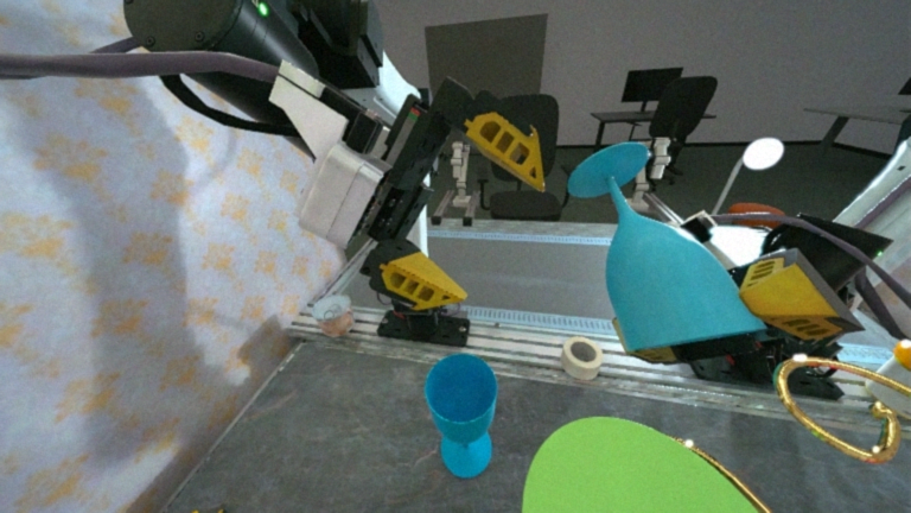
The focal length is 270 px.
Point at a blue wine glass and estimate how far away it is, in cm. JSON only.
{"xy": [463, 386], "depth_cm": 36.7}
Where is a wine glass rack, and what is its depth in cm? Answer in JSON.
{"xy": [891, 436], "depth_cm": 9.9}
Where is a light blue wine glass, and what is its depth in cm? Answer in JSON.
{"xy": [658, 260], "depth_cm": 19.1}
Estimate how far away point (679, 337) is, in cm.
17.1
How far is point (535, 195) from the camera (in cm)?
196.4
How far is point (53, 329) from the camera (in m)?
0.30
